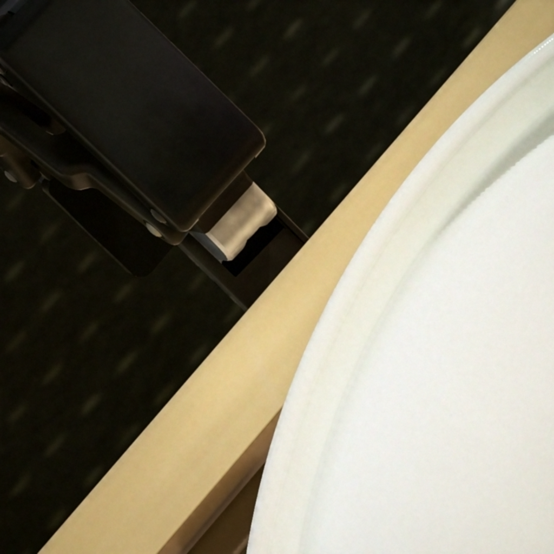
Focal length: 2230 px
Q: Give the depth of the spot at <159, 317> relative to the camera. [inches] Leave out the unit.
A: 44.1
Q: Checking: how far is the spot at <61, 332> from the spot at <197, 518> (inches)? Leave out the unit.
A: 27.0
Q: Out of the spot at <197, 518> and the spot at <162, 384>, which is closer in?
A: spot at <197, 518>
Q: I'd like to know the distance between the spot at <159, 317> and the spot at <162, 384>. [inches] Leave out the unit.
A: 1.4
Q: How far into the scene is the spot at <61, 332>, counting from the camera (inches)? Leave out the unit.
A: 44.1
